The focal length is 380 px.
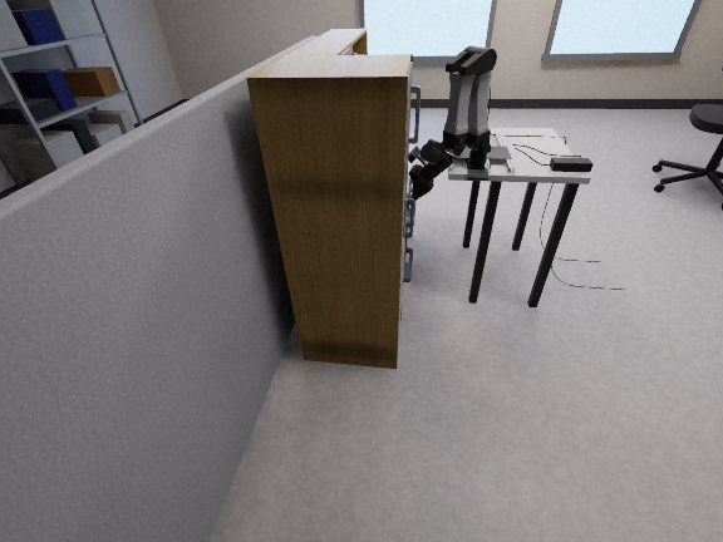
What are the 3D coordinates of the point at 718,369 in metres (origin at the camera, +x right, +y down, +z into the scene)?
(1.367, 0.377, 1.450)

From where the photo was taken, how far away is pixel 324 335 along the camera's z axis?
143.8 centimetres

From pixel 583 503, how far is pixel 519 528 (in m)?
0.214

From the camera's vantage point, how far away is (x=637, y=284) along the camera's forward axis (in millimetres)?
1851

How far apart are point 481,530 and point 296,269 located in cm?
93.8

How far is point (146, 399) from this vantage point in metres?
0.742

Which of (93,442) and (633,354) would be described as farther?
(633,354)

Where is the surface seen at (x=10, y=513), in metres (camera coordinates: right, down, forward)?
(-0.463, 0.320, 0.496)

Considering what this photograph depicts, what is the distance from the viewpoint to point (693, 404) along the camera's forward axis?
133.9cm

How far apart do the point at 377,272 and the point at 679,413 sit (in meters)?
1.168

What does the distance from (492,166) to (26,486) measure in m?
1.489

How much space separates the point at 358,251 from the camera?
1.170 m

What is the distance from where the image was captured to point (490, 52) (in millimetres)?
1124

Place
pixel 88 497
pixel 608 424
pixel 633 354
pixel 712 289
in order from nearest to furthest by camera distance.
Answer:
pixel 88 497
pixel 608 424
pixel 633 354
pixel 712 289

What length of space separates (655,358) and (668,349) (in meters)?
0.087

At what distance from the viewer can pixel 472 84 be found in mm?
1204

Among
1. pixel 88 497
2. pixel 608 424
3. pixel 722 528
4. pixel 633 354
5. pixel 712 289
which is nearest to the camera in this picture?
pixel 88 497

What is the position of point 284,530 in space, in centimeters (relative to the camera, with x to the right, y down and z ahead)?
(-22.1, 74.0, 107.6)

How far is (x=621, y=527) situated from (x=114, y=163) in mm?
1510

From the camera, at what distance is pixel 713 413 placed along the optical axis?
51.61 inches

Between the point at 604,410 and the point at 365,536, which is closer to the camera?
the point at 365,536

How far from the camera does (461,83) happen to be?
1.153m

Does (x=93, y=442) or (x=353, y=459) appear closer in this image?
(x=93, y=442)
